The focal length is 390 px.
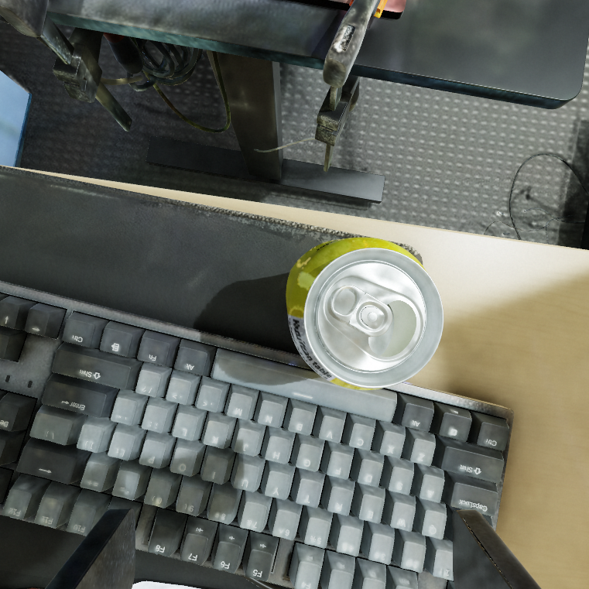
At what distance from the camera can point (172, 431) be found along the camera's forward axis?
239 millimetres

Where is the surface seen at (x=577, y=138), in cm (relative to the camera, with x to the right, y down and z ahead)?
(78.3, -43.5, 104.4)

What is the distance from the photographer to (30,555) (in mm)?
269

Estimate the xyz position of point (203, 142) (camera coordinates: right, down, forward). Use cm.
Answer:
(-25.1, -42.2, 103.4)

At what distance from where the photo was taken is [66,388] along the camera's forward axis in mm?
238

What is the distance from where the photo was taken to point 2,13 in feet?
0.854

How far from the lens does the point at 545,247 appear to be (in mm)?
273

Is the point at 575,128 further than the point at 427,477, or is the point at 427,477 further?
the point at 575,128

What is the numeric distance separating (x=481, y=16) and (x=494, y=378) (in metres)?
0.283

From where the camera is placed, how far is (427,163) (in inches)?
41.02

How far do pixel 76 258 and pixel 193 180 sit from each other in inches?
32.78

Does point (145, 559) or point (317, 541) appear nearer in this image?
point (317, 541)

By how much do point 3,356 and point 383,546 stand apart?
253mm

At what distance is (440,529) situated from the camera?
0.241 meters

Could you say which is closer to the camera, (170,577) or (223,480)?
(223,480)

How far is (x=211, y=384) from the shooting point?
0.243 metres

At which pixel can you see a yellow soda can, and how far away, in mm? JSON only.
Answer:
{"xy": [366, 330], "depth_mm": 152}

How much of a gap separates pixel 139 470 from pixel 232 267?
0.135m
